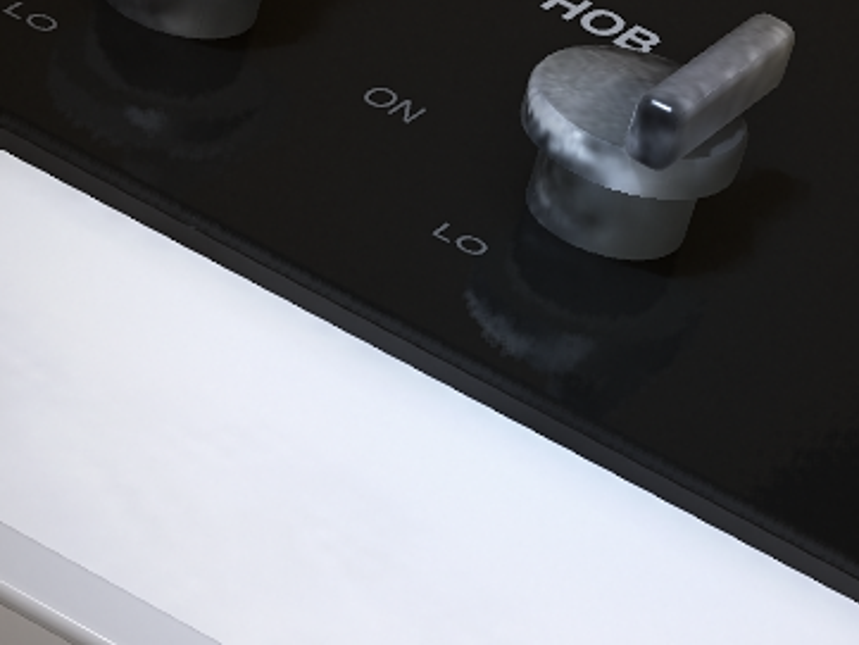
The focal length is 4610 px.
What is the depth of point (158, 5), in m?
0.80
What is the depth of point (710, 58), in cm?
76.9
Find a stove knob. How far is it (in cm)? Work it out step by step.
Pixel: (638, 132)
Edge pixels: (649, 52), (681, 242)
Apparent size = √((681 - 649)² + (242 - 52)²) = 193 px
True size ≈ 3.4 cm
Distance from the camera = focal length · true size / apparent size = 4610 · 3.4 / 193 = 81.2 cm
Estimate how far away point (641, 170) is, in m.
0.76
